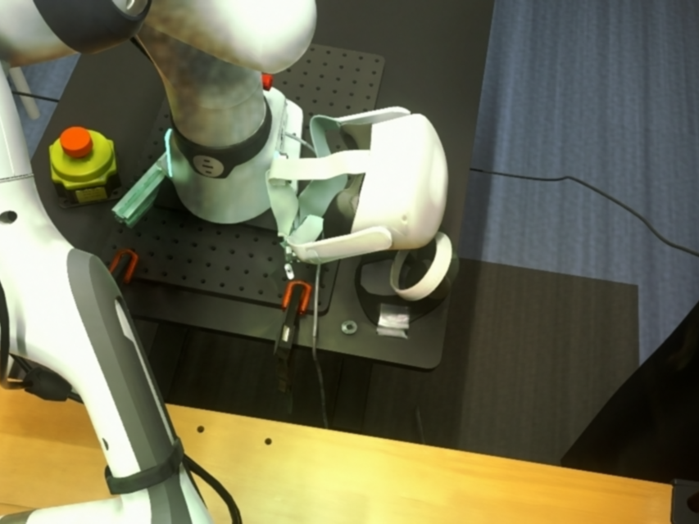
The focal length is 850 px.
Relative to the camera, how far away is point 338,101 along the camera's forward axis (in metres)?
1.257

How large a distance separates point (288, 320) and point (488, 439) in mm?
993

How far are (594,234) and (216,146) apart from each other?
143.0cm

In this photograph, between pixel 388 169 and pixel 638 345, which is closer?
pixel 388 169

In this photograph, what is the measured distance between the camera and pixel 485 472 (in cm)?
97.8

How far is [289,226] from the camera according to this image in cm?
110.3

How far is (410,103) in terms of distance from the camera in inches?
50.27

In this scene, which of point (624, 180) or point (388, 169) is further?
point (624, 180)

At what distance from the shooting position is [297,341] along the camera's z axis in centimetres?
107.0

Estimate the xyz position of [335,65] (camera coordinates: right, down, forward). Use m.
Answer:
(-0.021, -0.300, 1.294)

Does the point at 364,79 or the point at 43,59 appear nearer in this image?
the point at 43,59

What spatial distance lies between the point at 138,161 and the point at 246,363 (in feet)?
2.795

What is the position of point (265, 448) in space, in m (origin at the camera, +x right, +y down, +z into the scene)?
(-0.098, 0.216, 0.983)

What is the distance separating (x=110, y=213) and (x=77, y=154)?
9.6 cm

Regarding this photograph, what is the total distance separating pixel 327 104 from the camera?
4.115 feet

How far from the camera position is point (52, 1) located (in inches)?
19.48

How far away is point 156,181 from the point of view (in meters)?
1.142
